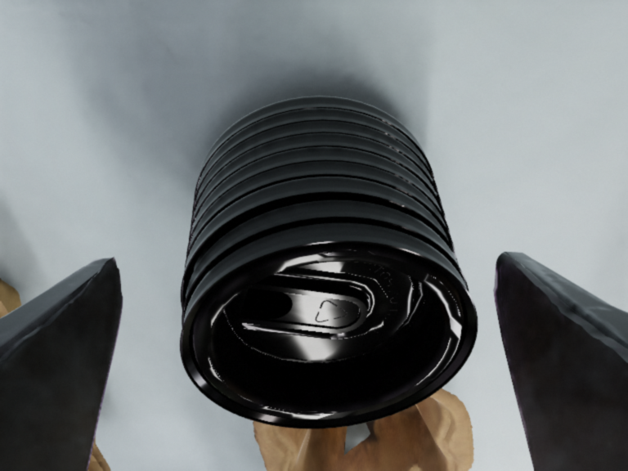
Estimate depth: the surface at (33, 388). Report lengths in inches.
4.2 in.
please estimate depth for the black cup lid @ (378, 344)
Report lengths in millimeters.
230 mm.
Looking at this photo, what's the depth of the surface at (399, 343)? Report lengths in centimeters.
23.2 cm.
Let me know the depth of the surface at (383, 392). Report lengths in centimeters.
22.6 cm.
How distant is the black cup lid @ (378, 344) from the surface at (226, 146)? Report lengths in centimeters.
8.6 cm.
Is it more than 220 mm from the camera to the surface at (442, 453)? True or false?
True.
